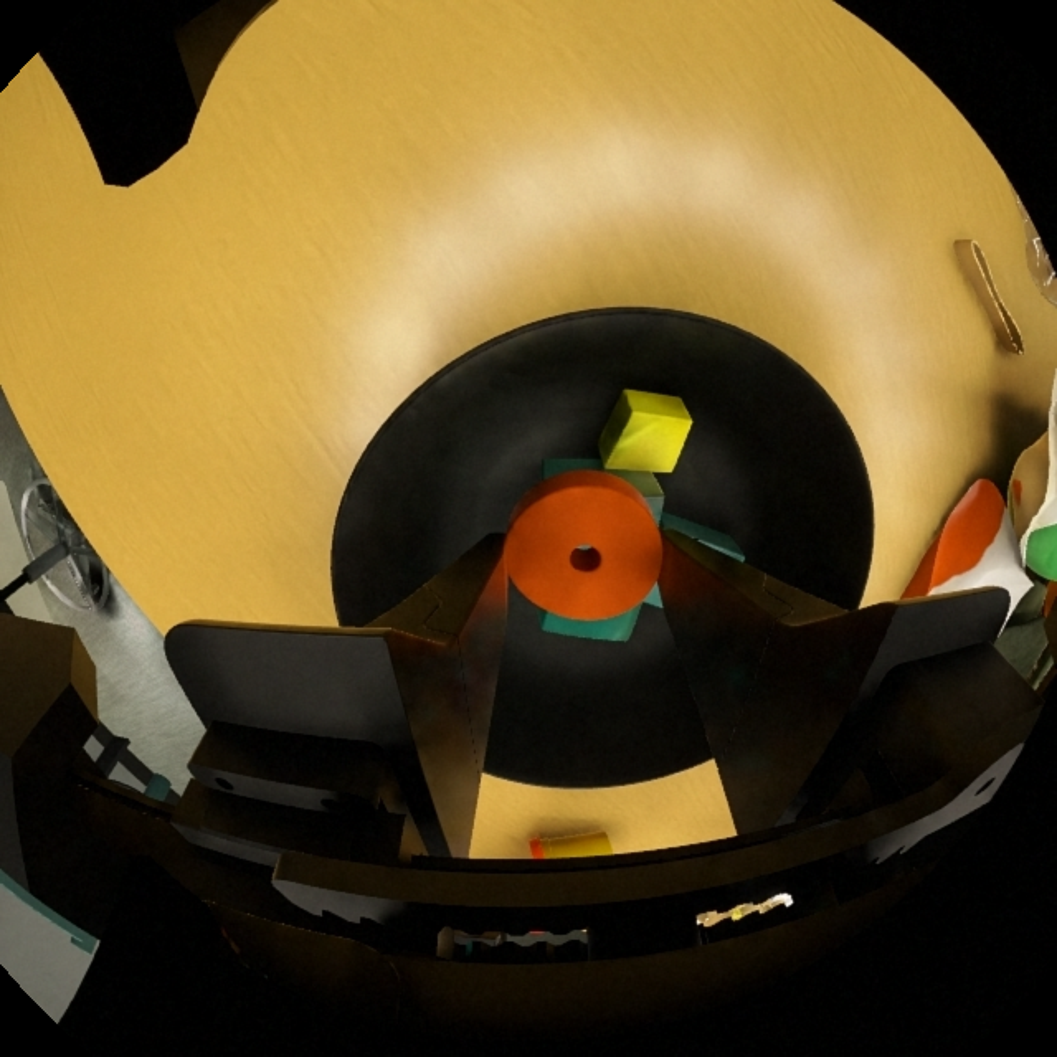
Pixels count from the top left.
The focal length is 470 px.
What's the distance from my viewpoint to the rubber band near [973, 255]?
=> about 4.8 in
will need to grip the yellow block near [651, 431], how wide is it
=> about 1.1 in
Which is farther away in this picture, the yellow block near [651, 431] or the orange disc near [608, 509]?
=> the yellow block
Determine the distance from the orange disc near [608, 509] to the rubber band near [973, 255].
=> about 9.0 in
